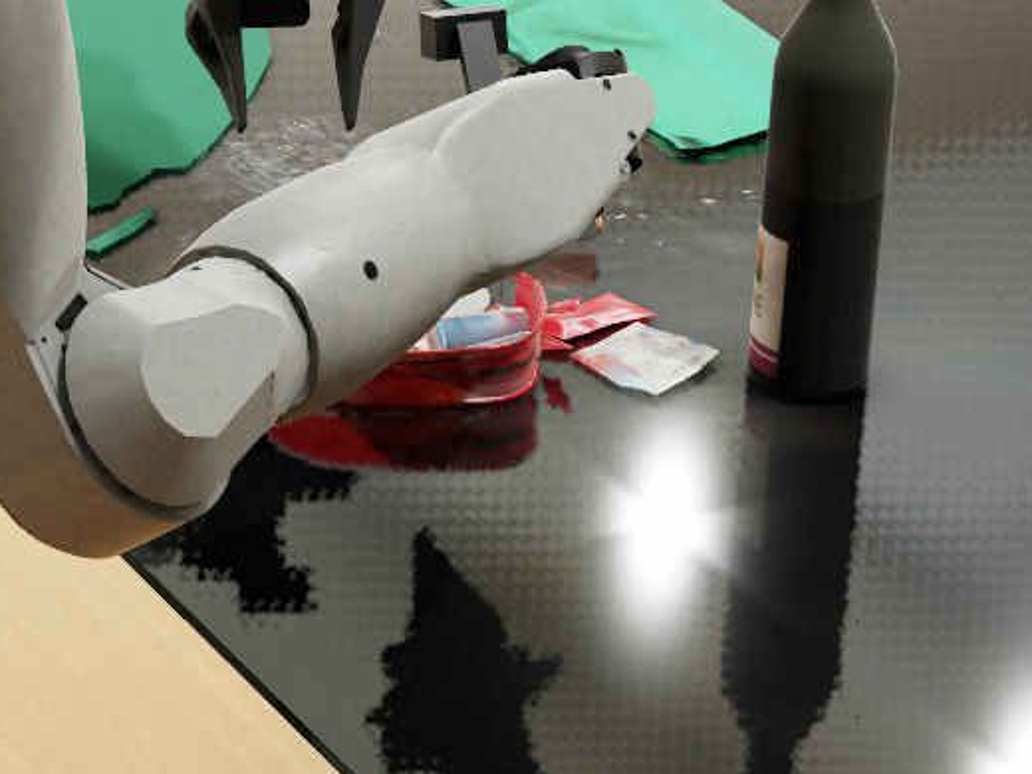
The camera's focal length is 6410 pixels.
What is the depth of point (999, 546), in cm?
346.7
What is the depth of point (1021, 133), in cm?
394.4
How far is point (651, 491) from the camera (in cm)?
349.9
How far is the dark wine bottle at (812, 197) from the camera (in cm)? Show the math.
Real size ~ 6.8 cm
Endpoints: (762, 193), (884, 203)
Size in pixels = sqrt((884 - 762)**2 + (203 - 193)**2) = 122 px
Depth = focal length * real size / size in pixels = 6410 * 6.8 / 122 = 357.3 cm
